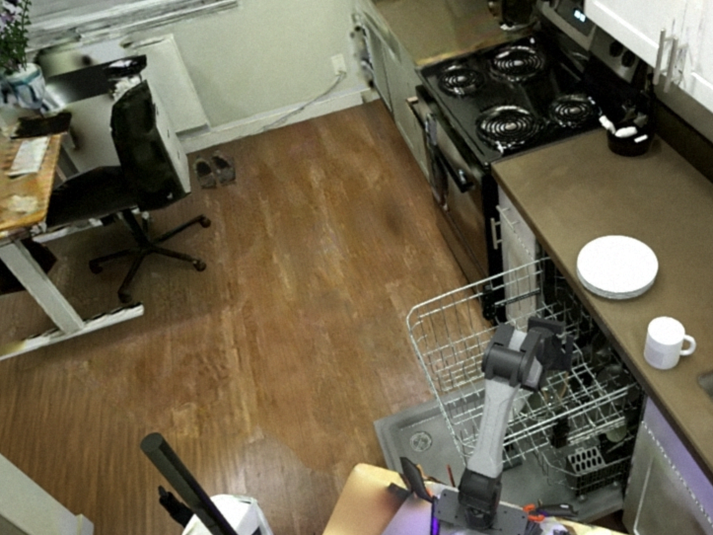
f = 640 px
Find the depth of the cabinet door near (652,503). (in centimeters)
~176 cm

Which is closer to where the photo was taken from, the dishwasher rack near (486,308) or the white plate near (636,267)?
the white plate

how wide would u say the white plate near (636,267) is
(in centimeters)
~20 cm

Q: distance between the cabinet door near (652,503) and the dishwasher rack near (486,308)? (in centimeters)
~72 cm

